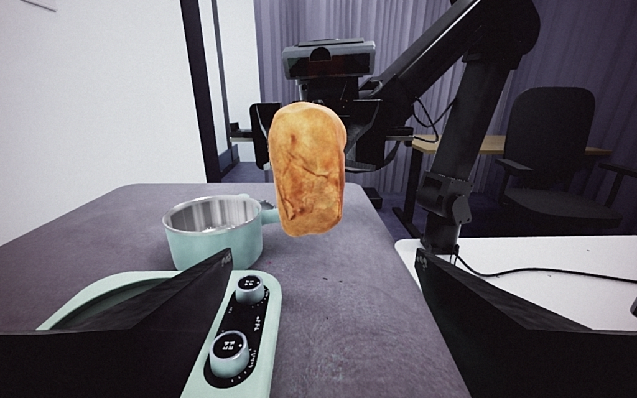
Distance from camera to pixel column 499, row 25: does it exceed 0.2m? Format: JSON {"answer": true}
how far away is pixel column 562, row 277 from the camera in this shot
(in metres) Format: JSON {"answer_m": 0.446}
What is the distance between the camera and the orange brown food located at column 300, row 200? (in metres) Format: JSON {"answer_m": 0.166}
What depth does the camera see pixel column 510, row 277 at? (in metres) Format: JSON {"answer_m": 0.444}
